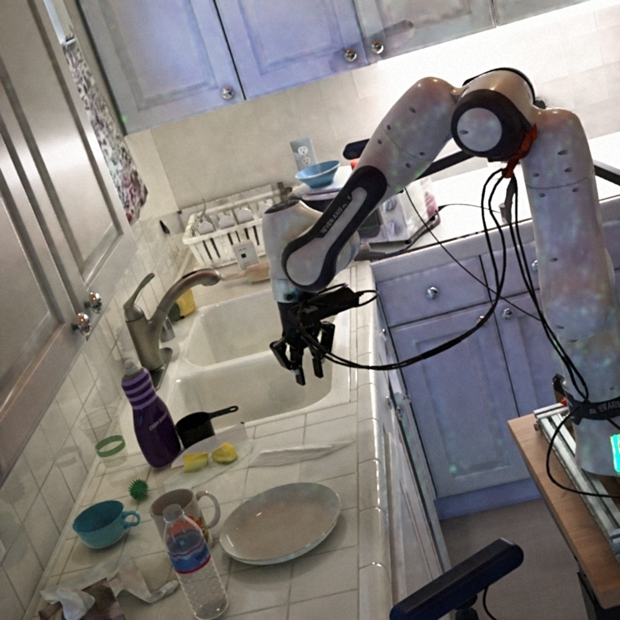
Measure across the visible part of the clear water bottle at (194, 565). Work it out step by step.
Real span ≈ 6.0 cm
Edge pixels: (175, 573), (212, 558)
Apparent span = sqrt((212 - 175)^2 + (573 - 558)^2) = 40 px
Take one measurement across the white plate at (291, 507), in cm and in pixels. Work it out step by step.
Real span ≈ 21.8 cm
Edge pixels: (221, 547), (340, 500)
Apparent span = sqrt((340 - 221)^2 + (547 - 500)^2) = 128 px
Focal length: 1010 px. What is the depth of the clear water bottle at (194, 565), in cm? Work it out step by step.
Depth = focal length * real span / apparent span = 1010 * 6.0 / 40 = 151.5 cm
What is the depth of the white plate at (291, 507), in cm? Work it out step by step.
Depth = focal length * real span / apparent span = 1010 * 21.8 / 128 = 172.0 cm
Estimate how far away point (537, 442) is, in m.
2.008
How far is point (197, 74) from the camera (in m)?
2.985
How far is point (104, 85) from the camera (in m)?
2.988
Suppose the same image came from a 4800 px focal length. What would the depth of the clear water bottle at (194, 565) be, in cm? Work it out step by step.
Depth = focal length * real span / apparent span = 4800 * 6.0 / 40 = 720.0 cm
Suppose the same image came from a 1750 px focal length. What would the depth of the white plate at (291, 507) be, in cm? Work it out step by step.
Depth = focal length * real span / apparent span = 1750 * 21.8 / 128 = 298.0 cm
